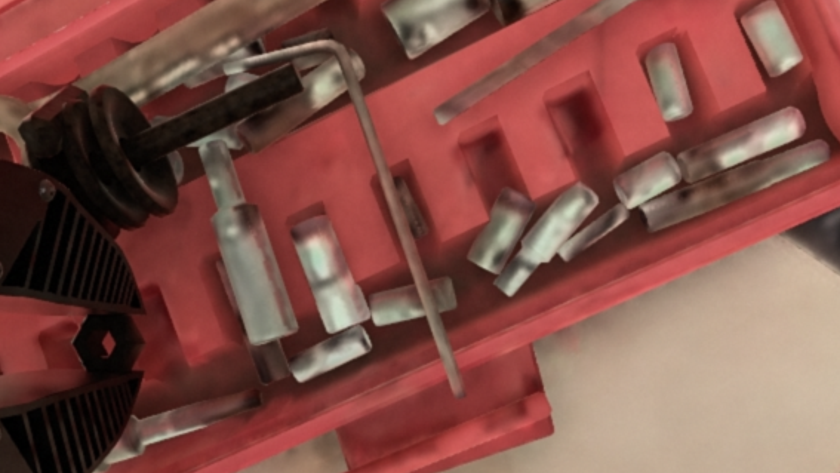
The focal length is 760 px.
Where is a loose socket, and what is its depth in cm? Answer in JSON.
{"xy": [342, 343], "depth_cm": 19.1}
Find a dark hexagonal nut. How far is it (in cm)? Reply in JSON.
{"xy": [104, 323], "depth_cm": 17.3}
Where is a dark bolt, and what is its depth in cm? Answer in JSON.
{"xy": [108, 141], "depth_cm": 16.3}
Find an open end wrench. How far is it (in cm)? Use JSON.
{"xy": [142, 74], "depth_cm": 18.7}
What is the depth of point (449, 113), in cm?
17.9
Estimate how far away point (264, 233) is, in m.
0.182
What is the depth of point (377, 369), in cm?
18.7
